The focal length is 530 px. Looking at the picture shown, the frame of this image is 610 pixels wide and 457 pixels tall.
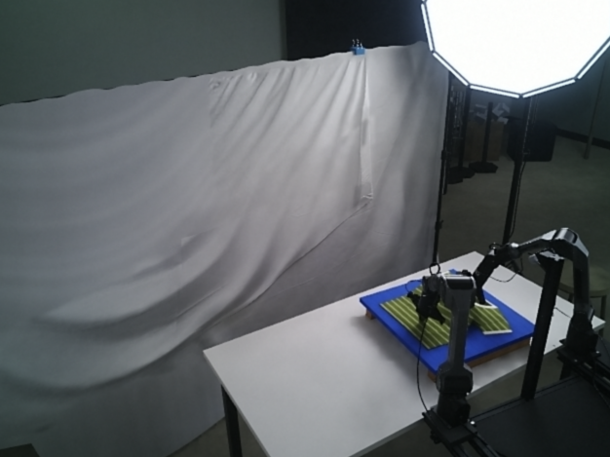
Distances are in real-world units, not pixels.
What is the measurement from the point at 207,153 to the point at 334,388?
3.316ft

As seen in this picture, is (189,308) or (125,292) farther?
(189,308)

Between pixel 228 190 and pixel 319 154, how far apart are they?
48.2cm

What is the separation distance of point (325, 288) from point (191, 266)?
2.873 ft

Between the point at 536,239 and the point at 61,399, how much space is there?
183.0 cm

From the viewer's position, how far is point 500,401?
2.714 metres

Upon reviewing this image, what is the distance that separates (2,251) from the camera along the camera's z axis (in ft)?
5.617

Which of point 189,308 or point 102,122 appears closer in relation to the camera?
point 102,122

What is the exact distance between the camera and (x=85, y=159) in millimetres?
1786

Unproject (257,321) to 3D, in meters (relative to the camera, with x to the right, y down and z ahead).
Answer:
(-0.234, 0.459, 2.626)

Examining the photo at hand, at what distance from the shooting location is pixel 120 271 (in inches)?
78.34

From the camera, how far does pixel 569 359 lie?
1.845 m

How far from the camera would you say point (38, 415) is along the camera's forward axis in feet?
6.459

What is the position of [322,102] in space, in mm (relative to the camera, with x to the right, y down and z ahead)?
(75, -556, 2341)

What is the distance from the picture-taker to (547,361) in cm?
297.2

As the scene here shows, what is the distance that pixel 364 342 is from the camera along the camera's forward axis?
2.002 meters

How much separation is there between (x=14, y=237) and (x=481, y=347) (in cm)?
160.9

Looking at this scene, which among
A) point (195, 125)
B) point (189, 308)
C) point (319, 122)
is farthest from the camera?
point (319, 122)

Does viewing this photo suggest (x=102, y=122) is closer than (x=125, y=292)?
Yes

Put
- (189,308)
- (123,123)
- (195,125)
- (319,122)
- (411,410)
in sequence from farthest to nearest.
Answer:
1. (319,122)
2. (189,308)
3. (195,125)
4. (123,123)
5. (411,410)

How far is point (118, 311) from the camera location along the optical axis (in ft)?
6.657

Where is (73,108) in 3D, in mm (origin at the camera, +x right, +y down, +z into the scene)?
(-744, -386, 1705)

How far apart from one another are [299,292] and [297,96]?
977mm
